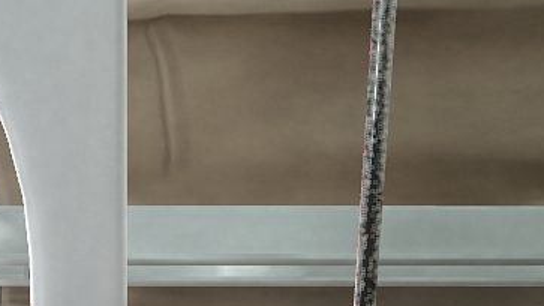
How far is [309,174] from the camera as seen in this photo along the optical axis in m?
0.49

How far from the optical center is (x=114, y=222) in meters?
0.10

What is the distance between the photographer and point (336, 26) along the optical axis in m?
0.50

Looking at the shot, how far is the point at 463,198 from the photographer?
505mm

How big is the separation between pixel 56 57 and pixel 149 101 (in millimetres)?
394

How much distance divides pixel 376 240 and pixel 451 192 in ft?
1.32

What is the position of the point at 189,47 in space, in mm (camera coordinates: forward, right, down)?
(493, -47, -60)

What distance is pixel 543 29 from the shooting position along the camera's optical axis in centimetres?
51.0

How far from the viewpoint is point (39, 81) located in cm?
10.0

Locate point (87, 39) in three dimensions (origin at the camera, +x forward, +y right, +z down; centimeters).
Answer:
(10.0, -2.2, -1.3)

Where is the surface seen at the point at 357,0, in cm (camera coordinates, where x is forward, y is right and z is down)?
(50.7, 4.8, -8.7)

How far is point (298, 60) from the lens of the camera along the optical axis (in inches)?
19.71

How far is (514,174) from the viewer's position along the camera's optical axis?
0.51 metres

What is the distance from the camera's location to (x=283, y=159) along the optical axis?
0.50 meters

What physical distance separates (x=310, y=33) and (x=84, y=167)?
0.41m
